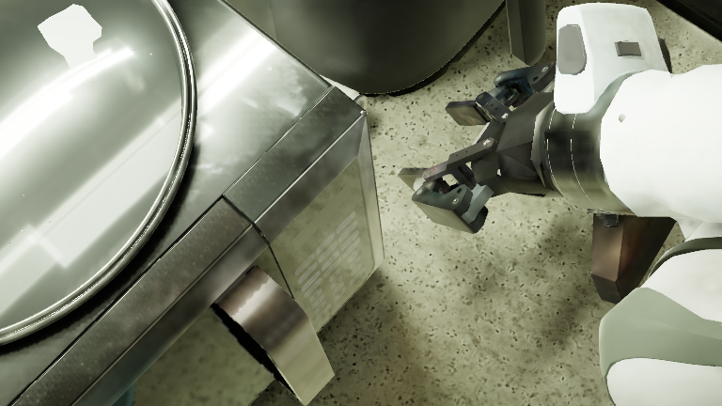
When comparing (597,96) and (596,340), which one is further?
(596,340)

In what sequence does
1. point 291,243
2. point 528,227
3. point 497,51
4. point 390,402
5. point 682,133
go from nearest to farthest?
point 682,133, point 291,243, point 390,402, point 528,227, point 497,51

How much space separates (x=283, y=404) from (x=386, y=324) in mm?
104

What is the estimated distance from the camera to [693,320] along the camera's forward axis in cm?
47.2

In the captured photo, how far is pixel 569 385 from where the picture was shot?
29.13 inches

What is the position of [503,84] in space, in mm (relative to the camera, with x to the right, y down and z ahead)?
(108, -90, 716)

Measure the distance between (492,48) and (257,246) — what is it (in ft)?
1.381

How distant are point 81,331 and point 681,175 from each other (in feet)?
1.067

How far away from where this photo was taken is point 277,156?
20.39 inches

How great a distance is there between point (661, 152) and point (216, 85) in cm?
24.9

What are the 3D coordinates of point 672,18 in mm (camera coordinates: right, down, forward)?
(284, -168, 859)

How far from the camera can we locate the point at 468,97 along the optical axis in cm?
84.1

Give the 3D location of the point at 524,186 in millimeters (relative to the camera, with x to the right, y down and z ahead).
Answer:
(110, -11, 634)

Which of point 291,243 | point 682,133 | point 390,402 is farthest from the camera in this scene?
point 390,402

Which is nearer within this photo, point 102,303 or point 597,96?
point 102,303

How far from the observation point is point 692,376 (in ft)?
1.531

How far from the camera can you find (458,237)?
0.792 meters

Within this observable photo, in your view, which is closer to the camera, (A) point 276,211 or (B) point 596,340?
(A) point 276,211

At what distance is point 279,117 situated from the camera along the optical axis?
0.530 metres

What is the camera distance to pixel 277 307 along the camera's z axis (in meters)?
0.515

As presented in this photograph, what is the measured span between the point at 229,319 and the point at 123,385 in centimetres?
7.9

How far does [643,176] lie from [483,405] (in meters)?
0.280

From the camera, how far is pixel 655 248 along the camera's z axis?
2.118 ft
